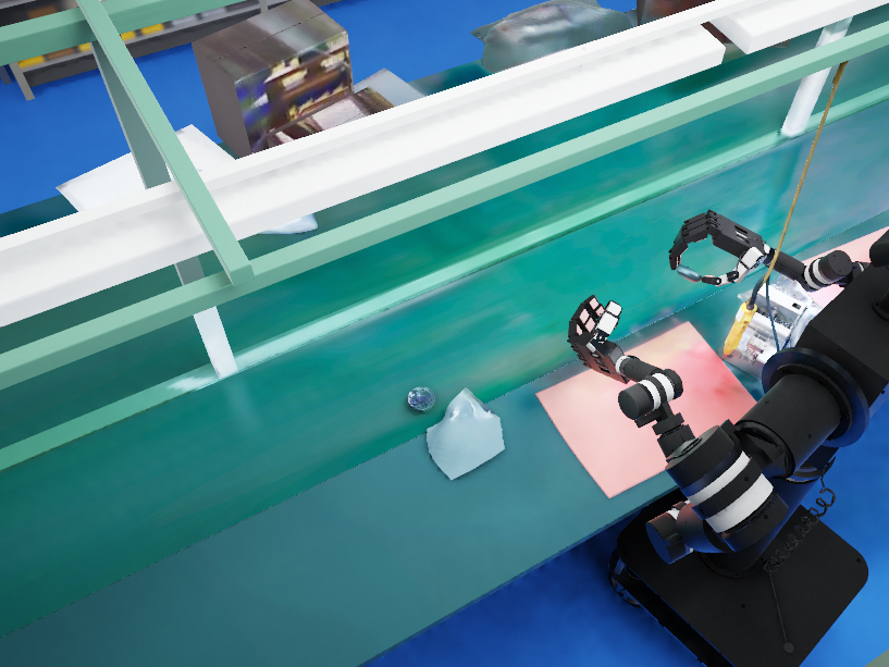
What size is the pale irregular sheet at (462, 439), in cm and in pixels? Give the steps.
Physical span ≈ 20.7 cm
Edges: (437, 465), (492, 410)
Span in the image = √((492 - 437)² + (465 - 410)²) = 78 px
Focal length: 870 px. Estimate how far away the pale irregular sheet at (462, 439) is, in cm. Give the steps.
Depth = focal length × physical span / span in the image = 870 × 20.7 / 78 = 230.9 cm
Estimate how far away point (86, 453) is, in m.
2.11
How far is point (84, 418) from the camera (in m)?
2.15
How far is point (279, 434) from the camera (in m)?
2.17
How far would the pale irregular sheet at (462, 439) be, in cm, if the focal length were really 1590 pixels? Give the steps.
Depth = focal length × physical span / span in the image = 1590 × 20.7 / 78 = 422.0 cm
